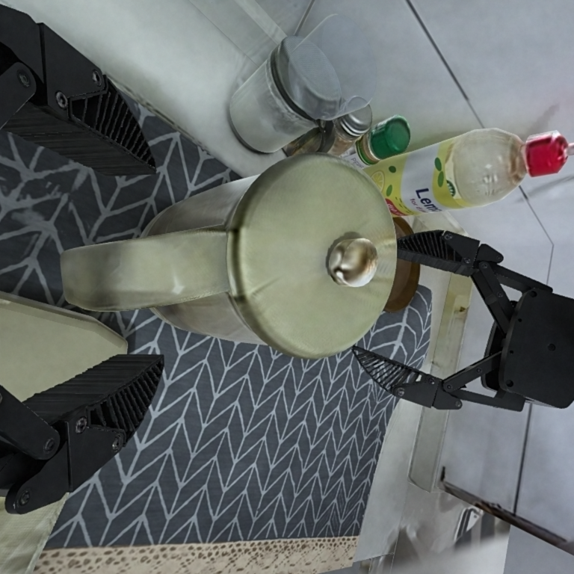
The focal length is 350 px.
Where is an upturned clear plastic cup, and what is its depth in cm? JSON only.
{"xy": [337, 63], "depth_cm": 27.3}
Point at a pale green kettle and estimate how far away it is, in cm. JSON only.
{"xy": [325, 276], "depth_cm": 20.9}
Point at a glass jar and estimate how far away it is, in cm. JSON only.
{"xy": [270, 102], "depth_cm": 31.3}
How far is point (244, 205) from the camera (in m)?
0.181
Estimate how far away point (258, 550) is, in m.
0.404
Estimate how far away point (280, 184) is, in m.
0.190
